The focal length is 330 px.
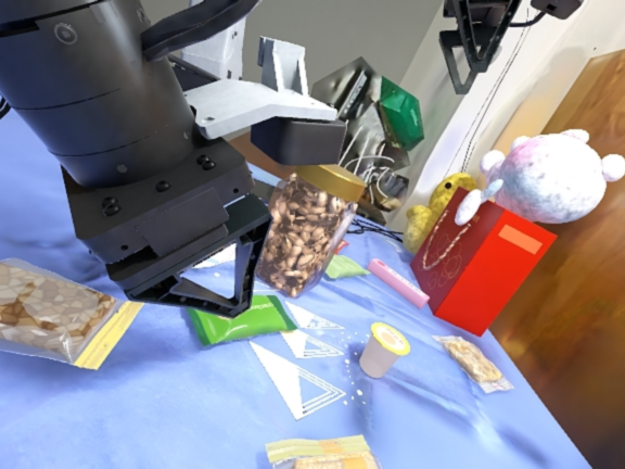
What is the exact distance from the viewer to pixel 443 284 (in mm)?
490

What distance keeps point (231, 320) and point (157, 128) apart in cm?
16.6

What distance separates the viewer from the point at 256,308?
28.2 centimetres

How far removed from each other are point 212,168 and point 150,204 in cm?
2.7

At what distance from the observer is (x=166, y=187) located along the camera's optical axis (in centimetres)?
12.9

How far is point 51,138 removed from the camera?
0.408 ft

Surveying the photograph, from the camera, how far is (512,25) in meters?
0.419

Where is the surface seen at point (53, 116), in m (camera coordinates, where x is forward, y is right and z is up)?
(0.117, -0.086, 0.039)

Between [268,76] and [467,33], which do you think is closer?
[268,76]

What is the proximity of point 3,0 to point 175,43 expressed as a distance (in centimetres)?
4.1

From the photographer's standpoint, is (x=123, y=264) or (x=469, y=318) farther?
(x=469, y=318)

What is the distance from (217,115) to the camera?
148 mm

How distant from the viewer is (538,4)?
321 millimetres

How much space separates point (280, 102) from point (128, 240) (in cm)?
8.8

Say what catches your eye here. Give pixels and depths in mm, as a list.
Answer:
- jelly cup (383, 339): 284 mm
- pink box (400, 288): 496 mm
- clear snack packet (469, 358): 373 mm

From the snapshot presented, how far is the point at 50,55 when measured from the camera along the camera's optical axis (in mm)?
105

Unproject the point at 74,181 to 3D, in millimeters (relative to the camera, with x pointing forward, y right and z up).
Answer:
(146, -100, 22)

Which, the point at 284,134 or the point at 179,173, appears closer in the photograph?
the point at 179,173
